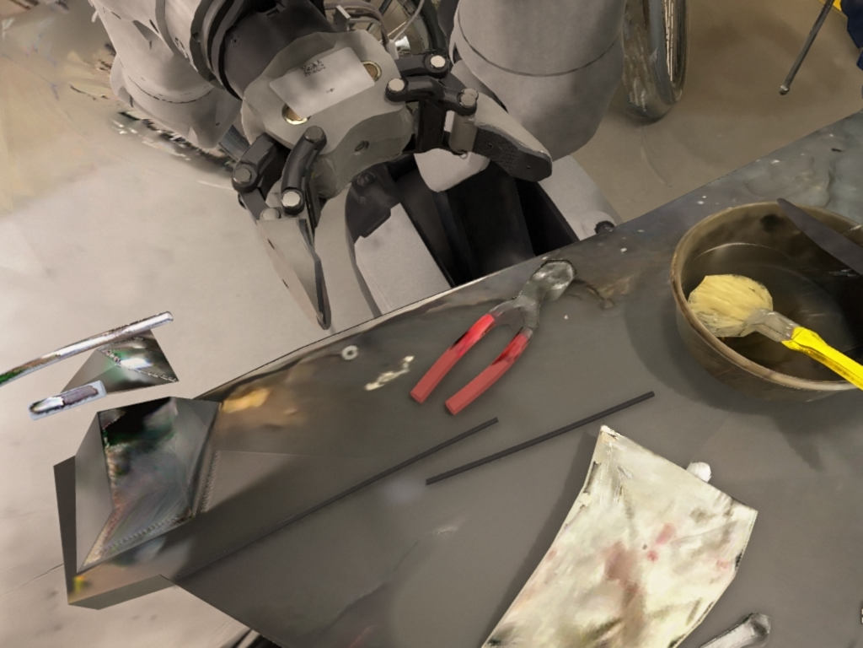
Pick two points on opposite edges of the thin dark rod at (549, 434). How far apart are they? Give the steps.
Real size ≈ 20.2 cm
Endpoints: (426, 483), (654, 394)
Size in the image = √((654 − 426)² + (483 − 394)²) = 245 px
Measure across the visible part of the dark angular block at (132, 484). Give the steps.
Real size ≈ 10.7 cm
Endpoints: (76, 485), (203, 483)
Size in the image = √((203 − 76)² + (485 − 483)²) = 127 px
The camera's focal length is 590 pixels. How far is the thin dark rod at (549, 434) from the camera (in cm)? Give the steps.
Depth = focal length × real size / size in the image = 590 × 20.2 / 245 = 48.6 cm
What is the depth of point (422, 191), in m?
1.578
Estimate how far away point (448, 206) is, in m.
1.294
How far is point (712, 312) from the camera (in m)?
0.496
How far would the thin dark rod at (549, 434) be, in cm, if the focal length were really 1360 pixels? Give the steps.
Depth = focal length × real size / size in the image = 1360 × 20.2 / 245 = 112.1 cm
